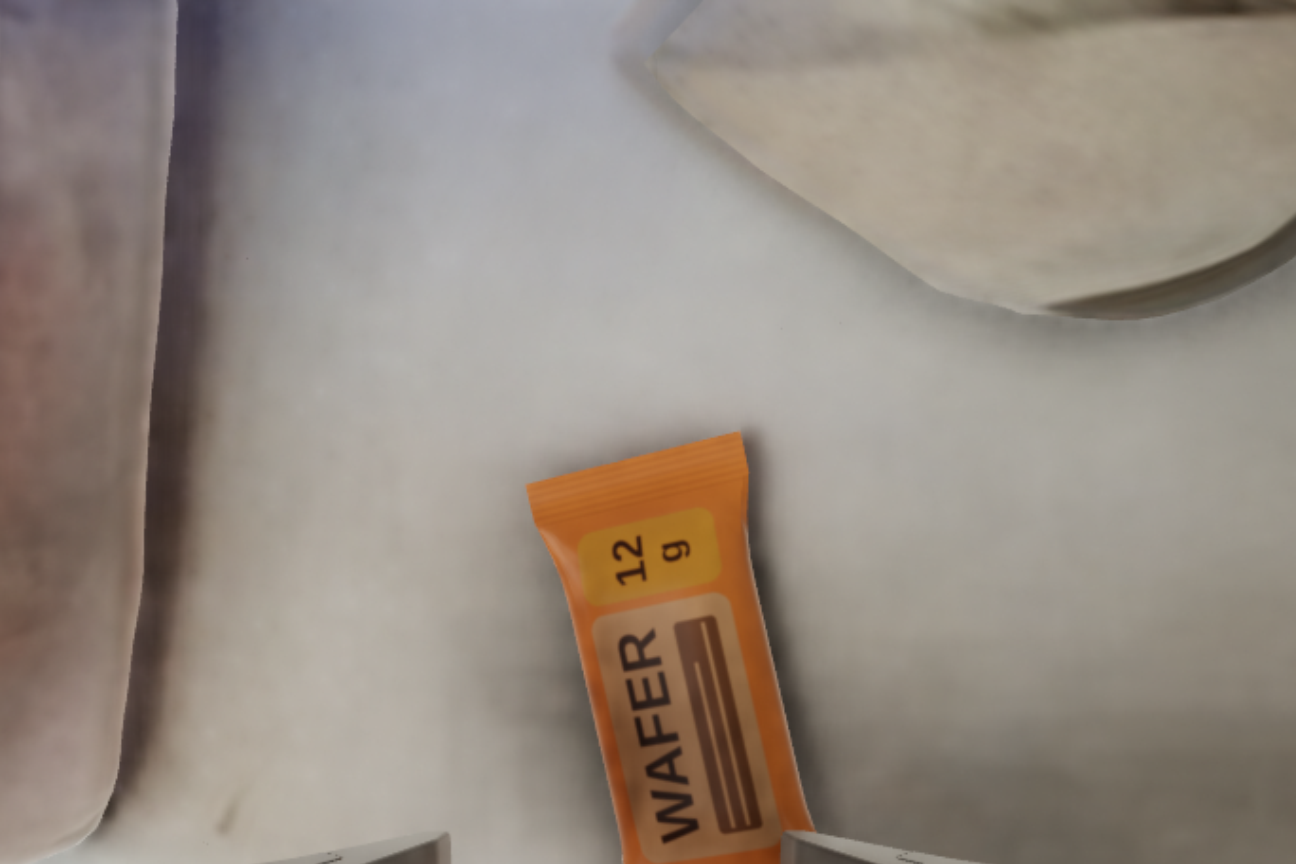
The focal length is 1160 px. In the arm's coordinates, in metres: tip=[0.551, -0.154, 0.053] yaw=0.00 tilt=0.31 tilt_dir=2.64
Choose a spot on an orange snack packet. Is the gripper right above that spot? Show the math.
Orange snack packet: at (703, 749)
Spot straight below the gripper: (648, 814)
Error right in the image ≈ 0.010 m
Error up in the image ≈ 0.014 m
Image right, in the arm's axes = (cos(yaw), sin(yaw)) = (cos(0.00), sin(0.00)) = (1.000, 0.000)
Image up, in the arm's axes = (-sin(yaw), cos(yaw)) = (0.000, 1.000)
Move = error right × image right + error up × image up = 0.010 × (1.000, 0.000) + 0.014 × (0.000, 1.000) = (0.010, 0.014) m
New position = tip + move = (0.551, -0.154) + (0.010, 0.014) = (0.561, -0.140) m
Distance to move = √(0.010² + 0.014²) = 0.017 m
Lined up (within 0.02 m)? 0.017 < 0.02, so yes
